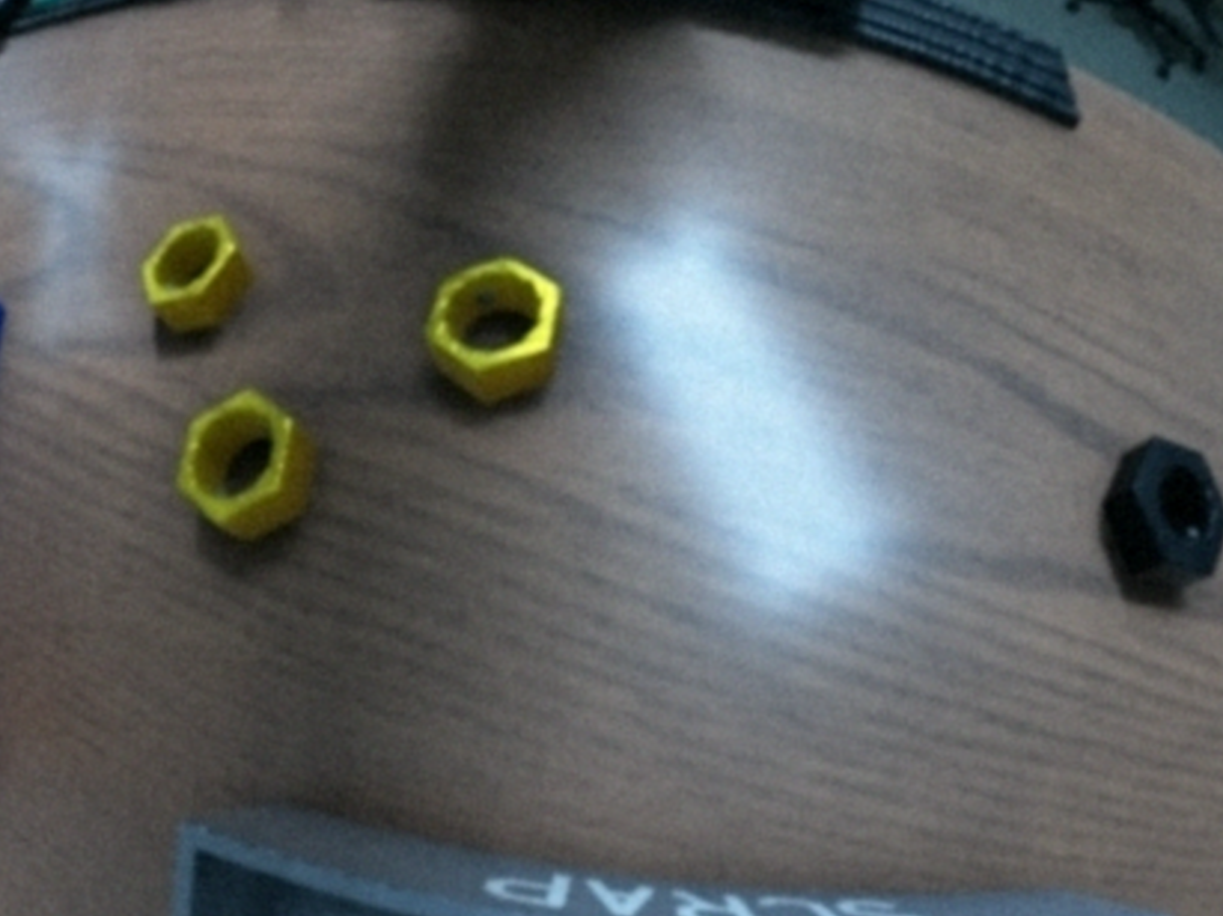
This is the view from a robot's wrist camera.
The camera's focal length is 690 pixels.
The real-world width of the hexagonal nut @ (501, 289) is close to 3.2 cm.
From the lens, the hexagonal nut @ (501, 289) is about 16.2 cm away.
Along the camera's viewing axis, the nut @ (1173, 554) is 14.2 cm out.
